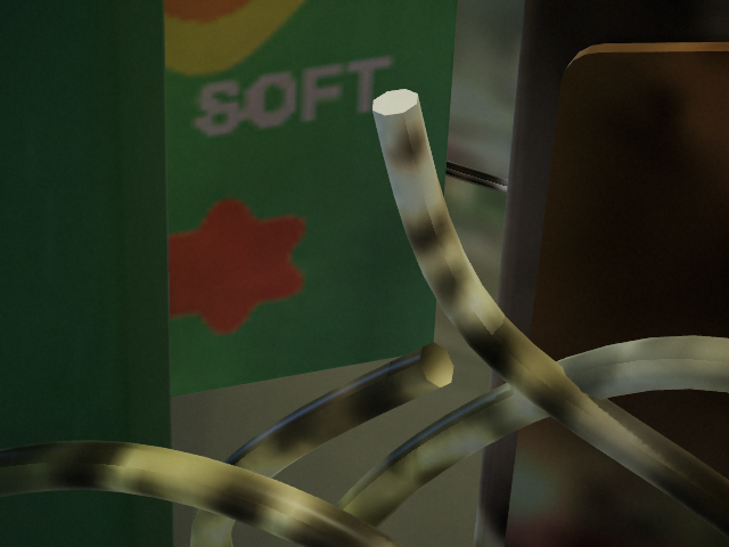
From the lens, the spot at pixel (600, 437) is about 472 mm away.
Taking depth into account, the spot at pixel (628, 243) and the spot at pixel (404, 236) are 159 mm apart.
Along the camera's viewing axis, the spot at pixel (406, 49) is 633 mm out.
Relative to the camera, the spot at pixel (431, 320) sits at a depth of 691 mm.
